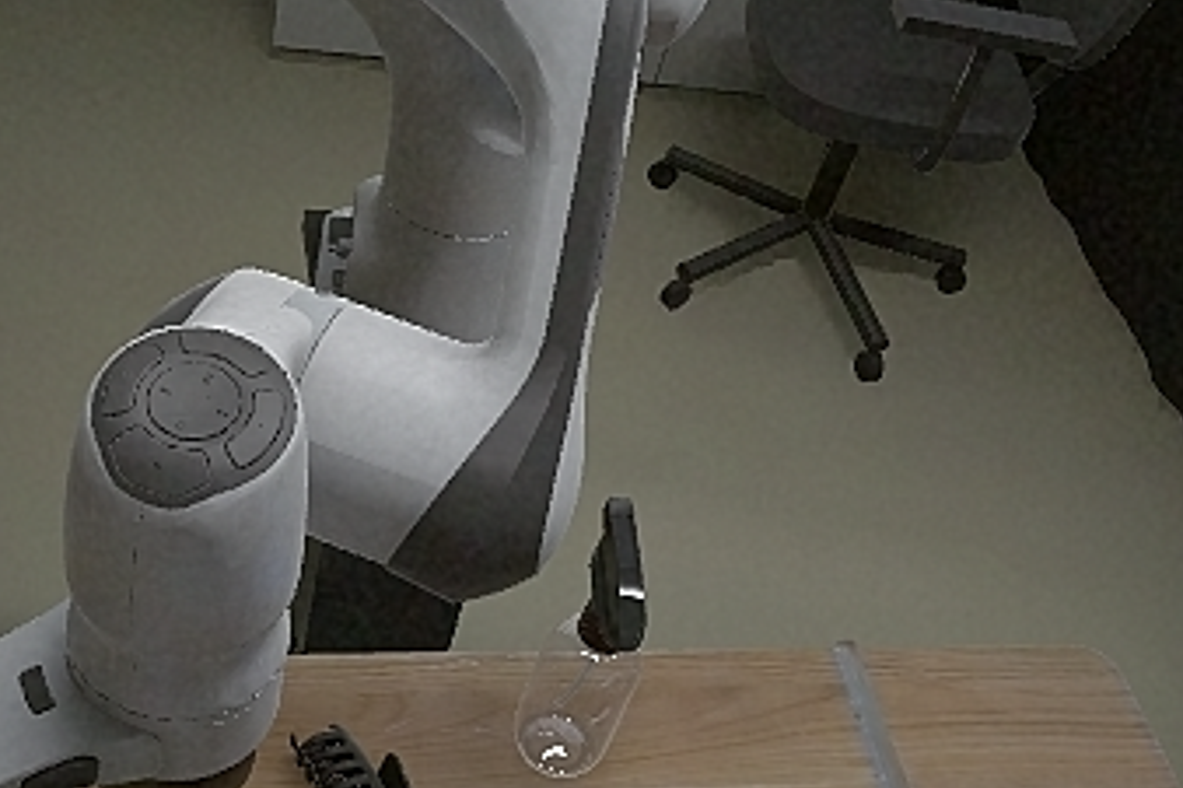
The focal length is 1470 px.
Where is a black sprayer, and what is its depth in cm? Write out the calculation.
Pixel: (624, 625)
Endpoints: (612, 498), (612, 654)
Apparent size = 654 - 498 = 156 px
Actual size ≈ 9.3 cm
Distance from the camera = focal length * actual size / apparent size = 1470 * 9.3 / 156 = 87.6 cm
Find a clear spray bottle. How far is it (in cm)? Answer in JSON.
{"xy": [565, 712], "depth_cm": 87.3}
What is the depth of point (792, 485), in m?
2.417
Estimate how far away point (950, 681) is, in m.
1.044
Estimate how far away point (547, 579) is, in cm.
219.1
